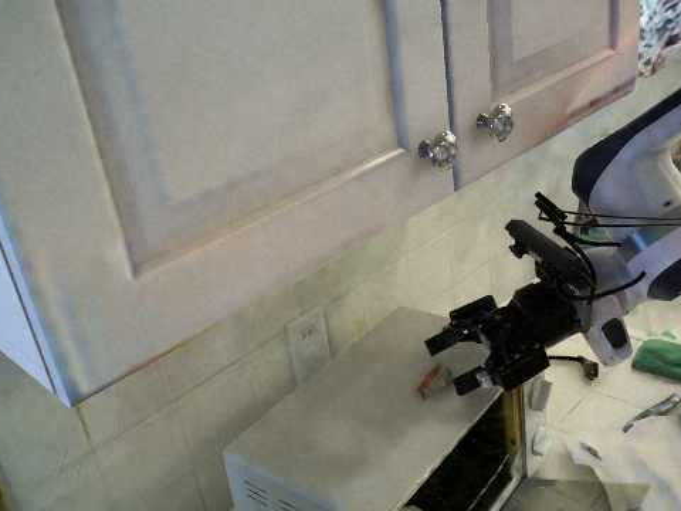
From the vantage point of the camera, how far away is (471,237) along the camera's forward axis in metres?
1.246

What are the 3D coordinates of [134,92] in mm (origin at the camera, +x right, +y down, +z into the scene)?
(-120, -94, 406)

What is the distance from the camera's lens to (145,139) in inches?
16.45

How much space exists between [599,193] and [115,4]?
557 millimetres

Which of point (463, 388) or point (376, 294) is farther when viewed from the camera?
point (376, 294)

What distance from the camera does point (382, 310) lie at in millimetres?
1111

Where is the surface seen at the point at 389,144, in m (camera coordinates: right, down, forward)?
(0.040, -0.091, 0.582)

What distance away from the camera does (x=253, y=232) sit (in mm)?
489

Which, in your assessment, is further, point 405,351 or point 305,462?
point 405,351

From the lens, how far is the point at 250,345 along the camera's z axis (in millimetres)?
928

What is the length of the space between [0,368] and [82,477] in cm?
17.4

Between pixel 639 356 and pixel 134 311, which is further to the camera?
pixel 639 356

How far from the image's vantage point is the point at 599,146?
30.01 inches

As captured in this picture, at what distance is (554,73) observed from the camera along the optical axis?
74.1 cm

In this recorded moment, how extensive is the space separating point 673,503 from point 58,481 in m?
0.735

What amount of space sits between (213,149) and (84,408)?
0.447 m

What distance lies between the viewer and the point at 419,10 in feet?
1.846
